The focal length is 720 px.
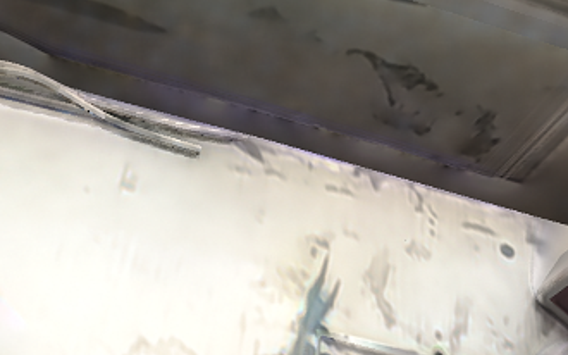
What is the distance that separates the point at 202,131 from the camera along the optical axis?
1.685 ft

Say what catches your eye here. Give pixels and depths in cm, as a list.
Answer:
- grey cable [33, 100]: 47.9 cm

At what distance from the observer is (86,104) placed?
48.8cm

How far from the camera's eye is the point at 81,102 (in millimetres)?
486

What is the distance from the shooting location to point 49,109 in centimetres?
48.3

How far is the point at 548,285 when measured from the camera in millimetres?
519

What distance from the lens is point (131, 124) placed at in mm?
495

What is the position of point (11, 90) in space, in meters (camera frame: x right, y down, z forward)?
(-0.184, -0.059, 0.476)

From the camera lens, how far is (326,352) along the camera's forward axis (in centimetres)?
44.1

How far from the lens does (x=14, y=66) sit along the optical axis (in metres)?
0.478

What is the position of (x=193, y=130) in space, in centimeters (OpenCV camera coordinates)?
(-6.5, -3.4, 51.2)
